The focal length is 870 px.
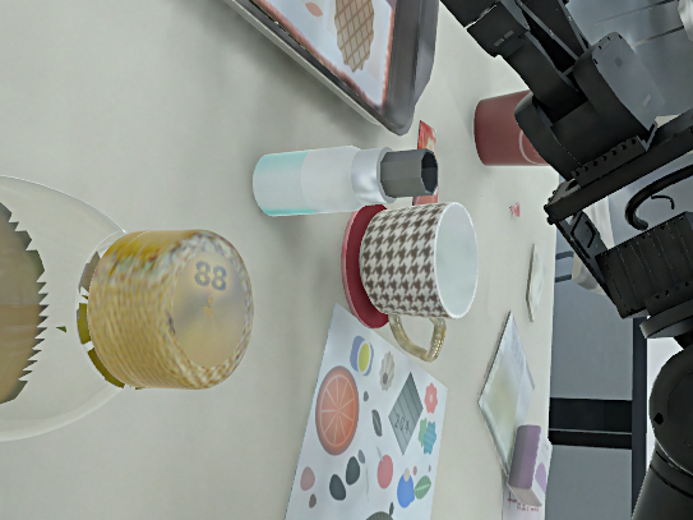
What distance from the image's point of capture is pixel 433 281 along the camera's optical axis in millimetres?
560

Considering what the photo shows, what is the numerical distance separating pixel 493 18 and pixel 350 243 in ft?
0.60

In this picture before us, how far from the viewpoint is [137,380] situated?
15.9cm

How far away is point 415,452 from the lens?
674 mm

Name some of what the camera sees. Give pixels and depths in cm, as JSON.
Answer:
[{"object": "dark gray serving tray", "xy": [417, 24], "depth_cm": 65.3}, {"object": "flat square packet", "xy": [511, 389], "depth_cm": 85.2}, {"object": "white brown patterned mug", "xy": [407, 268], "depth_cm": 56.7}, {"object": "small bottle", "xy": [392, 170], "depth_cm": 45.7}, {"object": "colourful printed sheet", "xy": [375, 481], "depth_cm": 61.5}]

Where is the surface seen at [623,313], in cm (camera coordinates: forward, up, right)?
(52.5, -3.2, 16.5)

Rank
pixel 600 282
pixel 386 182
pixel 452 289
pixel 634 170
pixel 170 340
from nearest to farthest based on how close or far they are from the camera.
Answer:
pixel 170 340 < pixel 386 182 < pixel 634 170 < pixel 600 282 < pixel 452 289

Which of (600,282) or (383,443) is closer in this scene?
(600,282)

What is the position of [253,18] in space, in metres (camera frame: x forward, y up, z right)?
(0.484, 0.134, -0.052)

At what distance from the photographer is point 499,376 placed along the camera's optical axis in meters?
0.83

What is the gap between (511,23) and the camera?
47.1cm

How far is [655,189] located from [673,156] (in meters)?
0.03

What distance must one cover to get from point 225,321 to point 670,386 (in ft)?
1.23

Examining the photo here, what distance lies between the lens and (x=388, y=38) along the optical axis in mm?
644

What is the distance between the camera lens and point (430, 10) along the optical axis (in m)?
0.67

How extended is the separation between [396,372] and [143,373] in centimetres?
50.2

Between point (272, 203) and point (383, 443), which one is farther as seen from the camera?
point (383, 443)

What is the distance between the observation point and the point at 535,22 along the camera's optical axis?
0.49 meters
